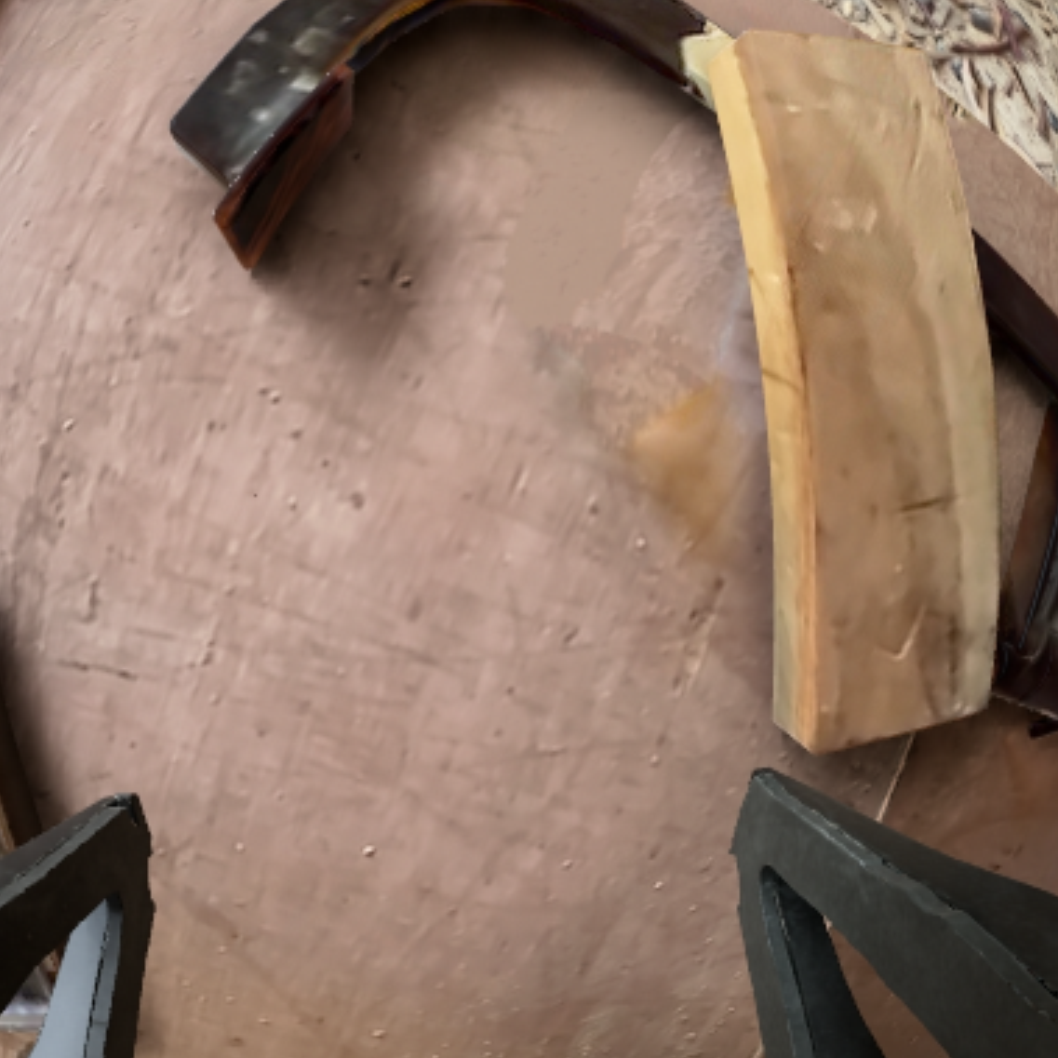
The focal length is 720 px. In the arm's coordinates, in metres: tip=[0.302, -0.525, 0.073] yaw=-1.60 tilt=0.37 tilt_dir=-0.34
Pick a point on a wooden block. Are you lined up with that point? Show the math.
Wooden block: pixel (914, 601)
Going straight down, the gripper lands at: (404, 701)
Offset right in the picture ≈ 0.118 m
Offset up in the picture ≈ 0.018 m
Picture right, in the arm's axes = (cos(yaw), sin(yaw)) = (cos(-1.60), sin(-1.60)) = (-0.029, -1.000)
Picture up, in the arm's axes = (-sin(yaw), cos(yaw)) = (1.000, -0.029)
Move = offset right × picture right + offset up × picture up = 0.118 × (-0.029, -1.000) + 0.018 × (1.000, -0.029) = (0.015, -0.119) m
New position = tip + move = (0.302, -0.525) + (0.015, -0.119) = (0.317, -0.644) m
Distance to move = √(0.015² + (-0.119)²) = 0.120 m
Lined up (within 0.02 m)? 0.120 ≥ 0.02, so no
